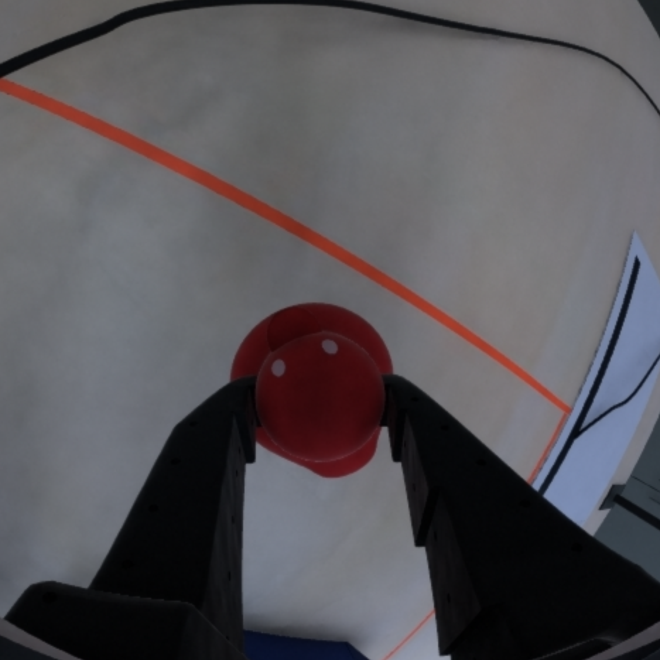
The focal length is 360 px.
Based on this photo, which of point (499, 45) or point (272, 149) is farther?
point (499, 45)

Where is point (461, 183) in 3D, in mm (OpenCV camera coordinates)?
(66, -74, 163)

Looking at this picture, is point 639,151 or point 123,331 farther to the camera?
point 639,151

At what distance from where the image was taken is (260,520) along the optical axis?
0.17m

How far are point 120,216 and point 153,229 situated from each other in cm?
1.4

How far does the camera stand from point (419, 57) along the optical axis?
0.459ft

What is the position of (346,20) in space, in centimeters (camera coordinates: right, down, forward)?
(0.7, -14.3, 12.5)

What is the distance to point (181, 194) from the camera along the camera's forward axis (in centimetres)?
12.4

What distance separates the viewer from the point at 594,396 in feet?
0.83

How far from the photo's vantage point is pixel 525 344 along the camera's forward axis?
20.5 cm

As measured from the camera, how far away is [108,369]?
0.13m

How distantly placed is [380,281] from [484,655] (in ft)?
0.48

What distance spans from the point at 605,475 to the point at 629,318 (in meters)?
0.20

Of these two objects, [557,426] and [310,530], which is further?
[557,426]

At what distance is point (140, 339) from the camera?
130mm

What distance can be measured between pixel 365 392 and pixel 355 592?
0.748 feet

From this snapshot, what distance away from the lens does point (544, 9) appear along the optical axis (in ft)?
0.52
